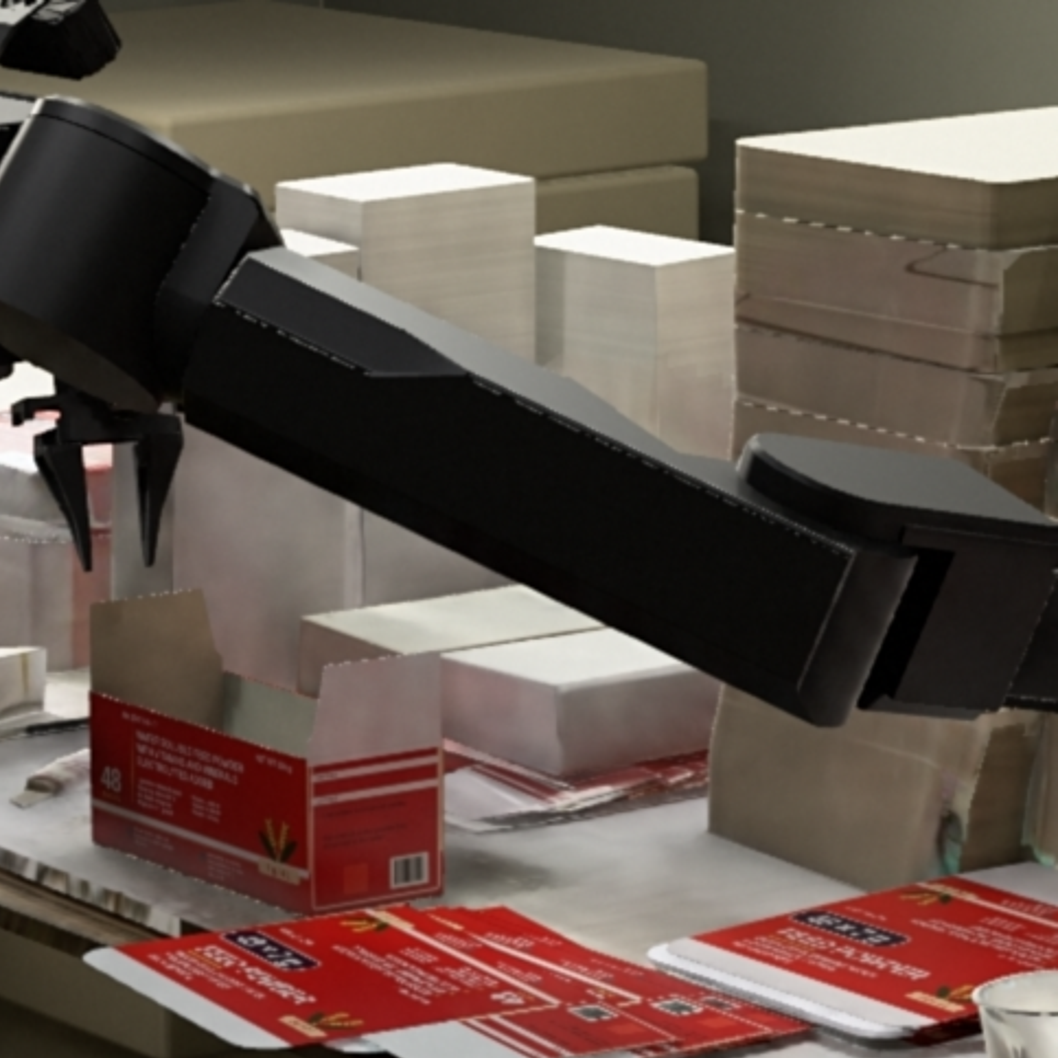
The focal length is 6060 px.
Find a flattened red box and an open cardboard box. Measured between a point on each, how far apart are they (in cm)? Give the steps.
Flattened red box: pixel (242, 978), depth ≈ 320.7 cm
Open cardboard box: pixel (364, 759), depth ≈ 335.4 cm
Gap in the image plane ≈ 13.6 cm
Depth gap = 335.4 - 320.7 = 14.7 cm
Distance = √(gap in the image plane² + depth gap²) = √(13.6² + 14.7²) = 20.0 cm
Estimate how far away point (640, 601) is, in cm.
271.3
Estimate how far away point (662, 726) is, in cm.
361.9
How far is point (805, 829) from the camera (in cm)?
344.6
